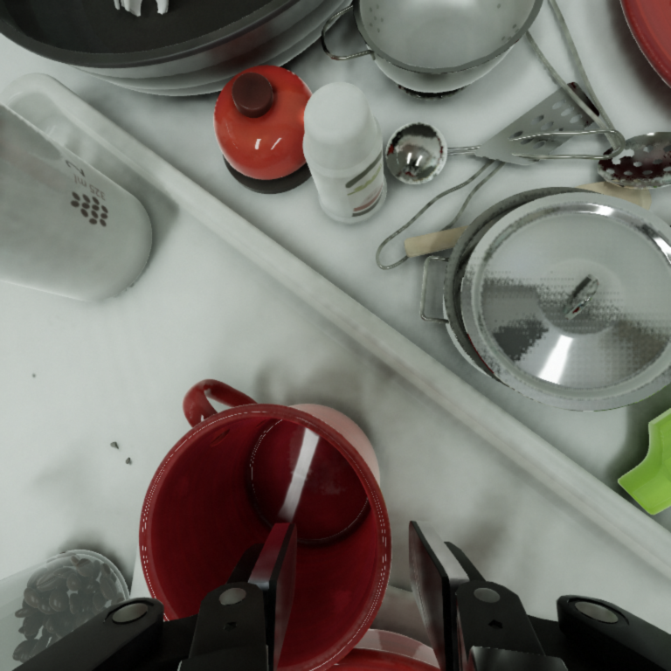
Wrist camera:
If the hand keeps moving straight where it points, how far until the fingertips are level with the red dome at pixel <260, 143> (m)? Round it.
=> ~0.06 m
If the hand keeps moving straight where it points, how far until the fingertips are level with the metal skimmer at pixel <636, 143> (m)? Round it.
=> ~0.06 m
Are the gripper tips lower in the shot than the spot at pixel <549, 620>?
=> no
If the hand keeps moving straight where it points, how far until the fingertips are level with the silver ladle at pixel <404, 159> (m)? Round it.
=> ~0.06 m
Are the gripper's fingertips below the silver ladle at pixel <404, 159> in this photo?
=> yes
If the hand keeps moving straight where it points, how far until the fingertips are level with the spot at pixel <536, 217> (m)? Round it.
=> ~0.03 m
